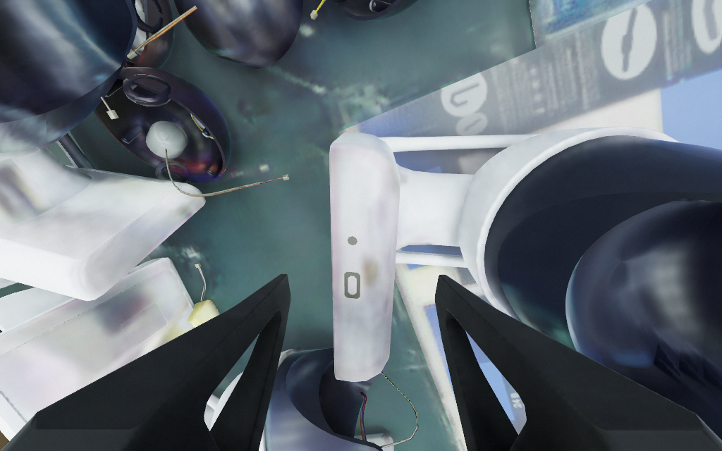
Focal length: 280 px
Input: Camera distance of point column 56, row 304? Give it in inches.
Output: 10.9 in
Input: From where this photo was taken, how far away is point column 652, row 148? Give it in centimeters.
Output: 10.2 cm
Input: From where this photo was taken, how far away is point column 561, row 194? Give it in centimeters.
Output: 10.8 cm
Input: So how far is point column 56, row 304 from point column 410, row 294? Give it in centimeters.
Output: 35.2 cm
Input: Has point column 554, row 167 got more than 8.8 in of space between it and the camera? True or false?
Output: false
